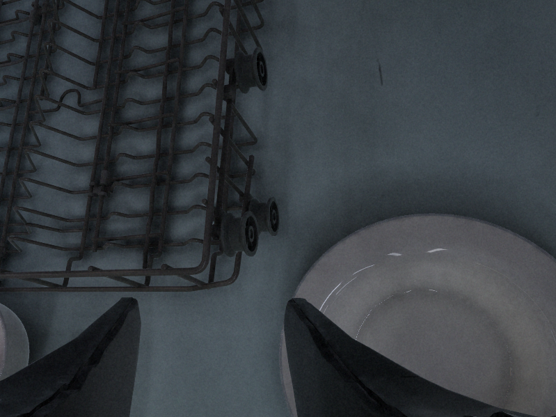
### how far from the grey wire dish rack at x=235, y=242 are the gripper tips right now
0.158 meters

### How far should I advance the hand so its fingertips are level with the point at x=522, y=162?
0.173 meters

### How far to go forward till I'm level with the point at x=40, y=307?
0.167 meters

